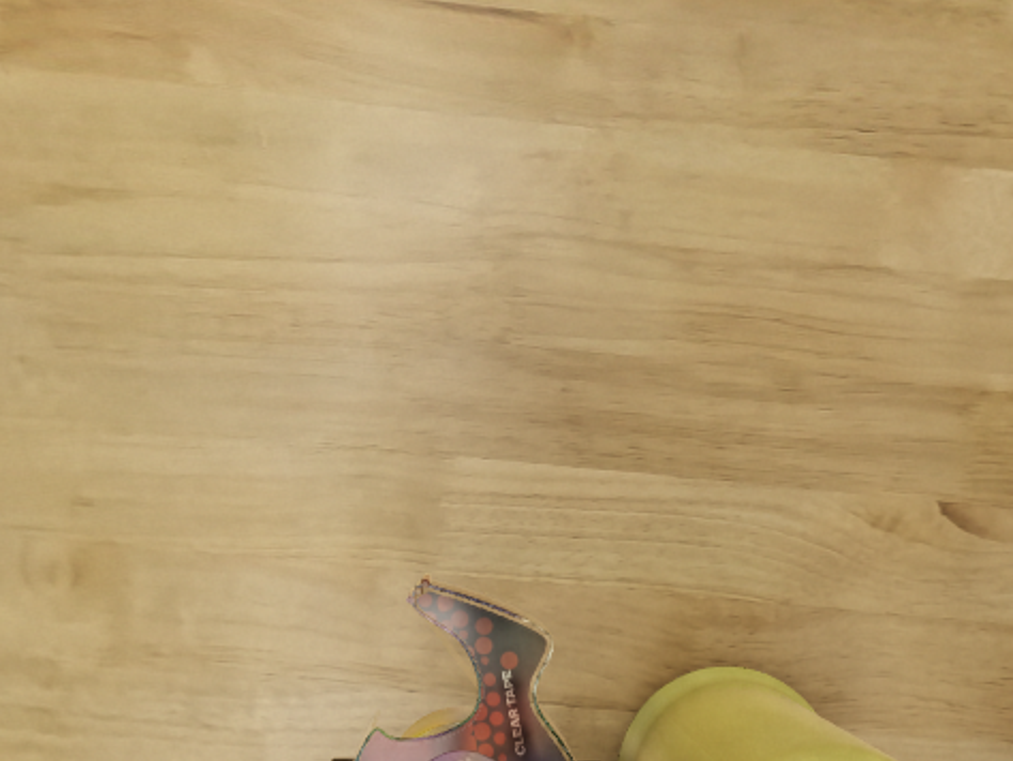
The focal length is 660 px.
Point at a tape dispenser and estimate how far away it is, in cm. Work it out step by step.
Location: (520, 742)
Endpoints: (356, 743), (568, 743)
Span in pixels = 568 - 356 = 212 px
Real span ≈ 5.6 cm
Depth = focal length × real span / span in pixels = 660 × 5.6 / 212 = 17.4 cm
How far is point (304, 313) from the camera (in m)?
0.286
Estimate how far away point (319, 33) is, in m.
0.293
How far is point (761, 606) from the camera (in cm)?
28.5
